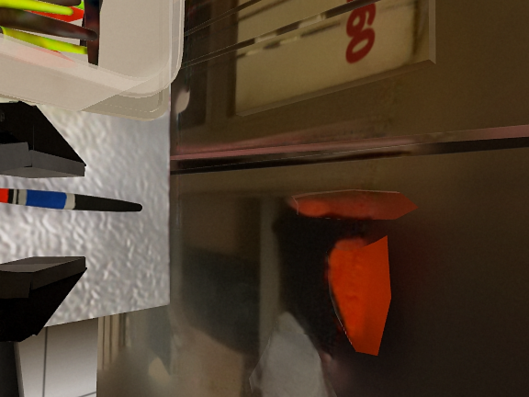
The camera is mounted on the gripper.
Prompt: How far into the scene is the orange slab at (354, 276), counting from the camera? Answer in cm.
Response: 34.1cm

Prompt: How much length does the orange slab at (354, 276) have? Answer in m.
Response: 0.096m

